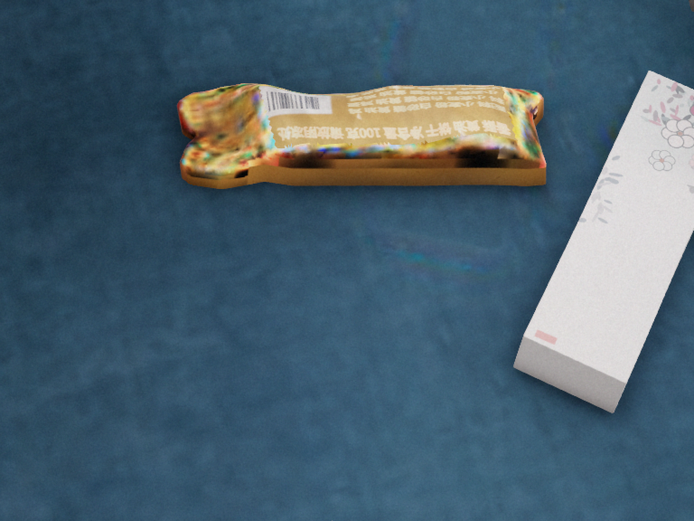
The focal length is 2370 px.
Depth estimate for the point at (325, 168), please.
1.30 metres
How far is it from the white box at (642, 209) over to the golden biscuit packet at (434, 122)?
0.12 metres
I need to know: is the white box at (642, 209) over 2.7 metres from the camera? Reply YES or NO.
NO
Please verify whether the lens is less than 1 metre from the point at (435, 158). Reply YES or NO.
NO
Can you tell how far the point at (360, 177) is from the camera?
1.31 metres
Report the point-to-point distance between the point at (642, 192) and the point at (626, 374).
0.11 metres
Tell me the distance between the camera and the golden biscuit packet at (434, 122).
1.30 metres
